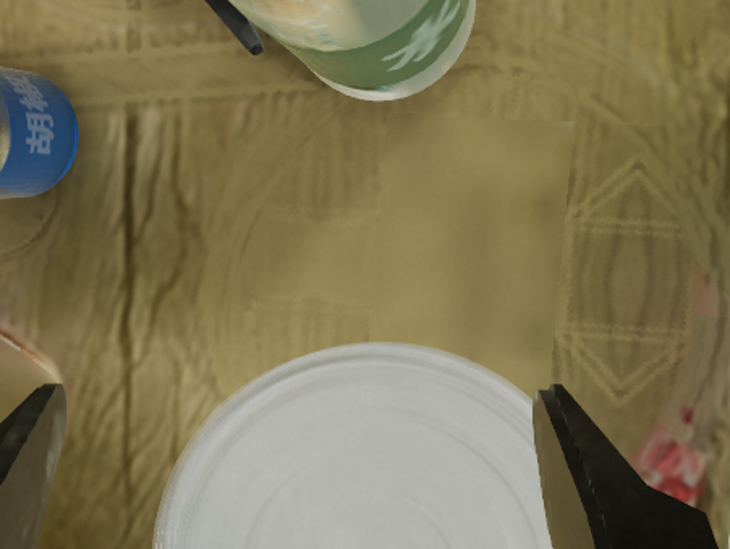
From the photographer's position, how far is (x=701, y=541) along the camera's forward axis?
11.8 centimetres

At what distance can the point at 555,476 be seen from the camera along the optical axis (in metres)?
0.140

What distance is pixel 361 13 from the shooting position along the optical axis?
9.84 inches

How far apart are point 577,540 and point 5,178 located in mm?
265

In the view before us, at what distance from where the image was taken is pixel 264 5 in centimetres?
24.2

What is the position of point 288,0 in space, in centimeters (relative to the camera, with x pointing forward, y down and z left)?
(23.7, -5.4, 1.5)

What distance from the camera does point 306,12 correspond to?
0.242m

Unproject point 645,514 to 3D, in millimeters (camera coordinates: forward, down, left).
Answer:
(122, 25, -29)

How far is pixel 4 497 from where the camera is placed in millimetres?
128

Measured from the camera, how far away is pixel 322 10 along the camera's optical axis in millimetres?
242

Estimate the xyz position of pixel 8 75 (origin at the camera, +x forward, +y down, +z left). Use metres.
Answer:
(0.361, -0.060, 0.108)

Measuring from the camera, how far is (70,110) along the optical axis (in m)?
0.388

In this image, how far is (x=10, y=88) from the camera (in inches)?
13.86
